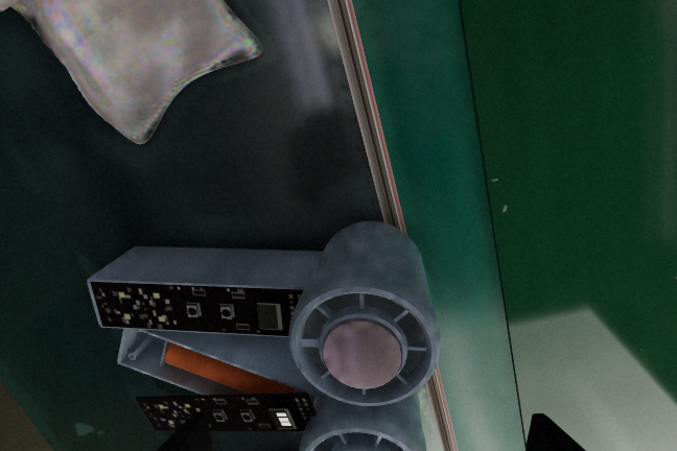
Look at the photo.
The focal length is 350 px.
Where does the surface at x=406, y=251 sit laterally compared with the fingertips in cm? No need to be exact.
Answer: 2 cm to the right
Which side would I find the surface at x=140, y=329 on relative to my fingers, left or right?
(A) right
(B) left
Answer: (B) left
In your own frame, how far and which ways do you need to move to touch the handheld fan at pixel x=354, y=289?
(A) 0 cm to the left, 2 cm down and 3 cm forward
(B) 0 cm to the left, 2 cm up and 3 cm forward
Answer: (B) 0 cm to the left, 2 cm up and 3 cm forward
In the camera's picture, would you move the gripper up or down to point at the surface at x=484, y=202?
(A) down
(B) up
Answer: (B) up
How far away along the pointing direction is the surface at x=484, y=202 from the gripper fingertips?
(A) 1 cm
(B) 2 cm
(C) 4 cm
(D) 9 cm
Answer: (D) 9 cm
How far does the arm still need to advance before the fingertips are even with the surface at x=140, y=329?
(A) 6 cm
(B) 3 cm
(C) 13 cm
Answer: (A) 6 cm
How far does the TCP still need to travel forward to reach the level of the surface at x=406, y=251?
(A) 14 cm
(B) 7 cm
(C) 28 cm
Answer: (B) 7 cm
